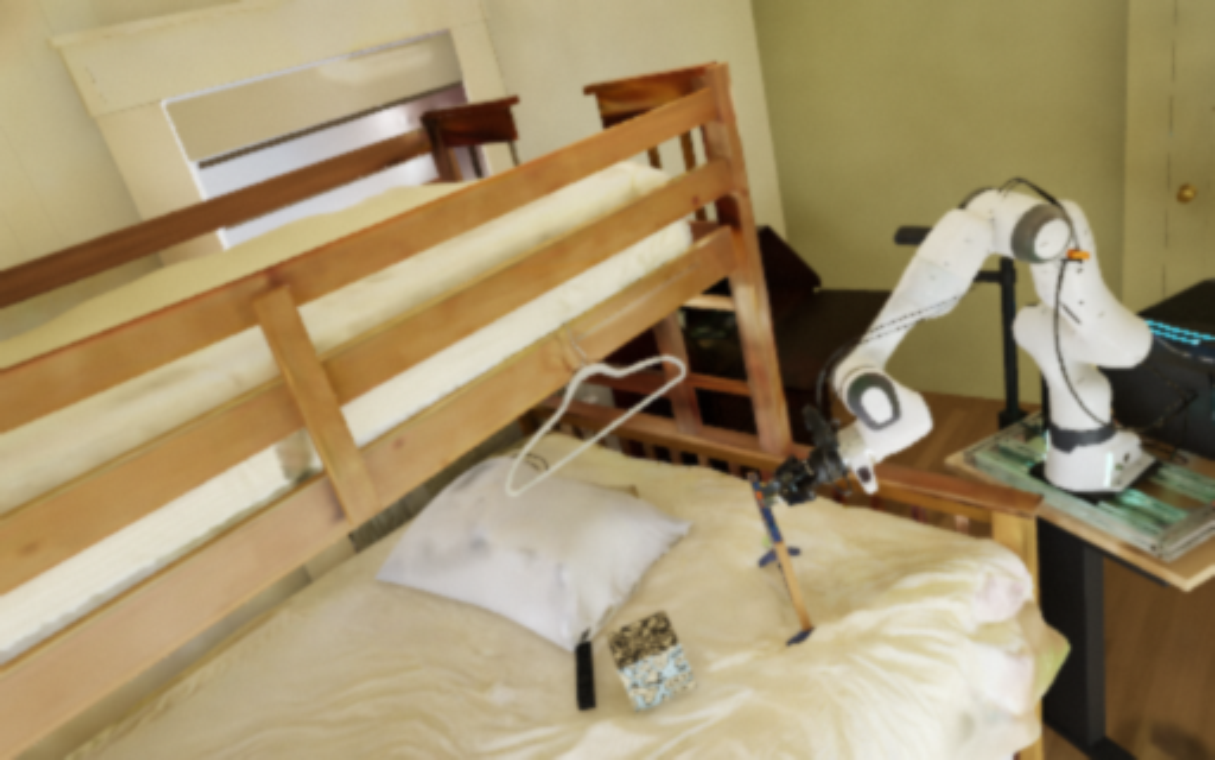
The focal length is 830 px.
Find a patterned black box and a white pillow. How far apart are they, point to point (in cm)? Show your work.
Patterned black box: pixel (649, 682), depth ≈ 156.4 cm
White pillow: pixel (551, 583), depth ≈ 179.9 cm
Offset across the image ≈ 23.9 cm
Depth offset = 179.9 - 156.4 = 23.5 cm
Total distance = √(offset across the image² + depth offset²) = √(23.9² + 23.5²) = 33.5 cm
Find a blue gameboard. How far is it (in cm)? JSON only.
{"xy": [774, 537], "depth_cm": 157.5}
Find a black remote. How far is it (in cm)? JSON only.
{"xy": [584, 647], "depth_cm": 174.4}
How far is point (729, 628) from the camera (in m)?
1.715
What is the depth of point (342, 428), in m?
1.154
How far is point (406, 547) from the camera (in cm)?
211.1
